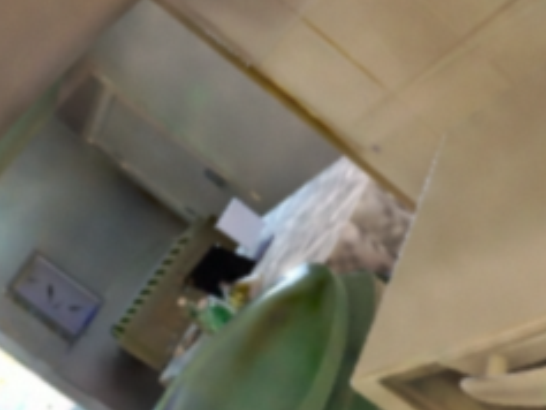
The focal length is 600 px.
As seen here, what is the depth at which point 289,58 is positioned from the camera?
60.4 centimetres

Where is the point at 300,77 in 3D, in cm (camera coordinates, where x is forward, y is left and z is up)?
(61.6, -2.7, 13.2)

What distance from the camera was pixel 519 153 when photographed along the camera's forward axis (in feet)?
1.004

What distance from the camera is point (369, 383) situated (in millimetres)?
295

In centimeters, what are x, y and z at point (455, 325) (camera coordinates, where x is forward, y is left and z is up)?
(25.4, -8.0, -5.4)

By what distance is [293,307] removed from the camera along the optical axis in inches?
17.78

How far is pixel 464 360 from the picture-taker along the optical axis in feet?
0.790

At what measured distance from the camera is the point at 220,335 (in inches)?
19.36

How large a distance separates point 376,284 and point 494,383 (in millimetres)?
244

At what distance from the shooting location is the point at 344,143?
66.4cm

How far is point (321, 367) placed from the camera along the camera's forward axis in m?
0.381

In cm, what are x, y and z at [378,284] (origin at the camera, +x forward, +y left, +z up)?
(45.9, -8.2, -6.2)

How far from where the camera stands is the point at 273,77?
0.637 metres
